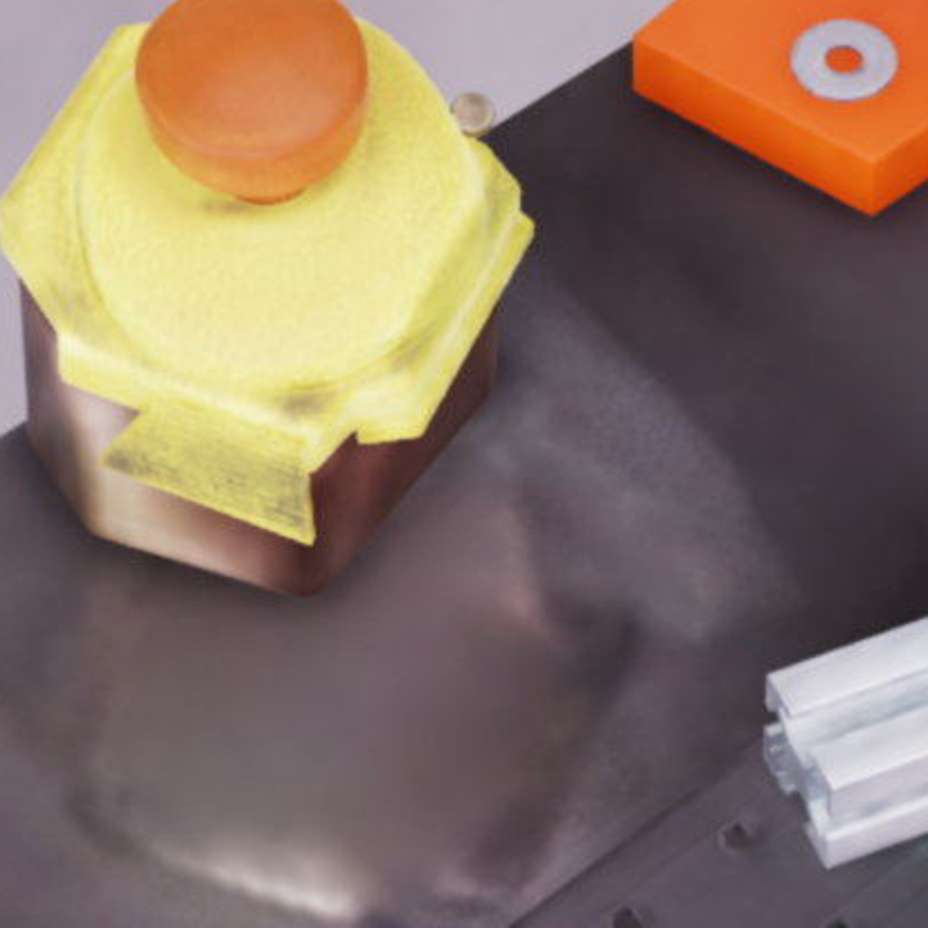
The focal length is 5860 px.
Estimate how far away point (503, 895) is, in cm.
100.5
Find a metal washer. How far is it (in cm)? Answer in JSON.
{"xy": [845, 34], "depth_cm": 109.7}
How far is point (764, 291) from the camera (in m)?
1.084
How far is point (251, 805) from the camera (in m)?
1.020
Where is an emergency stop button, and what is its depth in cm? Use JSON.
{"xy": [215, 199], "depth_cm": 100.9}
